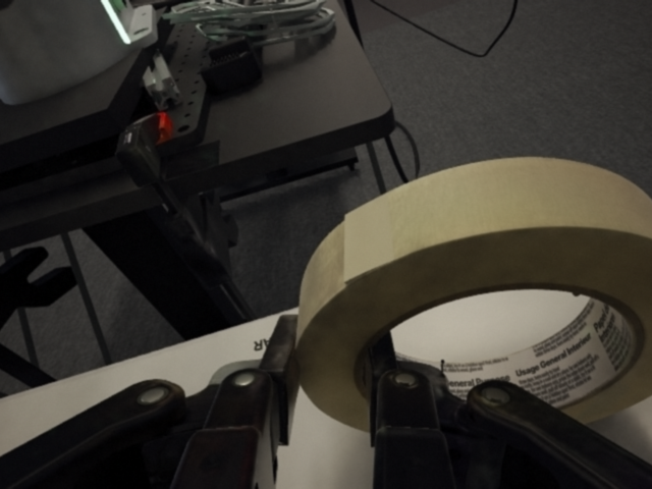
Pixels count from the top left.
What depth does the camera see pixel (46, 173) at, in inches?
Approximately 14.8in.

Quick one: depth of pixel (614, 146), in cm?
Approximately 128.3cm.

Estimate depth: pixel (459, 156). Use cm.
Approximately 147.2cm.

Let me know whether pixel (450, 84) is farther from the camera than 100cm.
Yes.

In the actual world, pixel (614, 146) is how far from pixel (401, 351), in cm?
Approximately 143.8cm.

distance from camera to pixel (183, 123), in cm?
Approximately 37.3cm.

